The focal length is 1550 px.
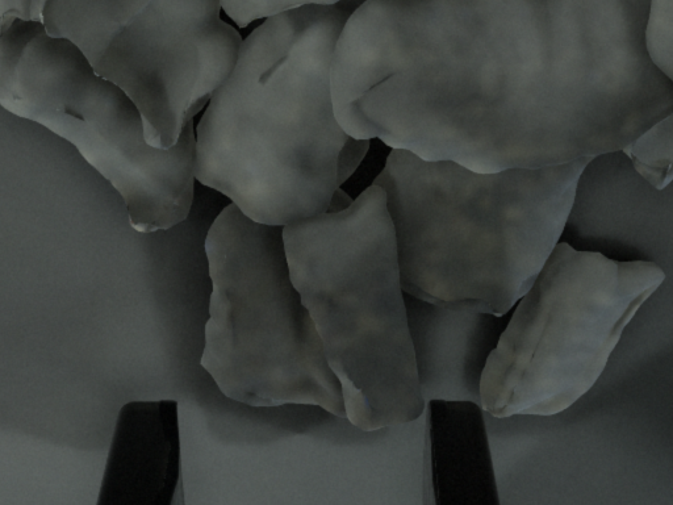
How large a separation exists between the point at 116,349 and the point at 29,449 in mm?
22

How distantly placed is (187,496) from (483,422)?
5.2cm

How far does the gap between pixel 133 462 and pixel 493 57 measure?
6.0 centimetres

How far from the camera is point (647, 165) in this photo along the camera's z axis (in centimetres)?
16.5

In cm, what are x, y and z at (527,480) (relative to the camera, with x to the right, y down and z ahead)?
(2.6, 3.1, 21.0)

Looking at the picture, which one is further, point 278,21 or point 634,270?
point 634,270

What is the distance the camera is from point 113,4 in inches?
6.13

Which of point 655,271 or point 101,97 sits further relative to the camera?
point 655,271

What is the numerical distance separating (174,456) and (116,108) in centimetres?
3.9

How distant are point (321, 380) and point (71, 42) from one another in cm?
4.8

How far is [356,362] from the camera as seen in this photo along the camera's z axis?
0.171m

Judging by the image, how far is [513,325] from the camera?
18.8 centimetres

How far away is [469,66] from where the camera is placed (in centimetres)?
14.5

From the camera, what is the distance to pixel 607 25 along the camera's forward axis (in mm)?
143

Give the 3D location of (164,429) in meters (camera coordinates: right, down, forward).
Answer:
(-0.019, 0.020, 0.174)

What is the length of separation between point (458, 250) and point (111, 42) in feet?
0.143

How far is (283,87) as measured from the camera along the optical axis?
15.8 centimetres

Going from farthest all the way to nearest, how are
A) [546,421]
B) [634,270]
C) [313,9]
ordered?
[546,421] → [634,270] → [313,9]

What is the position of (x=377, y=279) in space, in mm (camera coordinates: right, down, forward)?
(4, 3, 166)

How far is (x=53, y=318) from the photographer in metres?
0.190

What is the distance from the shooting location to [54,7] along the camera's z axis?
0.501 feet

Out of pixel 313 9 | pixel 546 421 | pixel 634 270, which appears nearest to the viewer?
pixel 313 9
